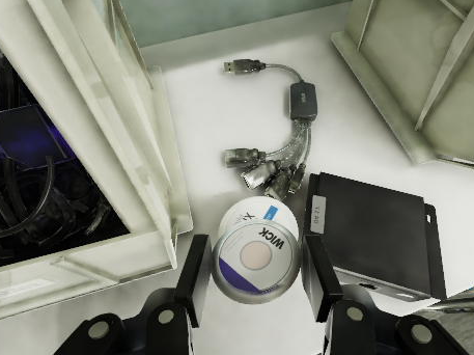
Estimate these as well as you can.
**How much is the width of the round disc container at <255, 267>?**
around 4.5 cm

**Is the round disc container at <255, 267> nearer to the camera than the black usb hub at <285, 181>, or the other way round?**
the round disc container

**Range to the grey bin at <130, 123>?**
around 14.9 cm

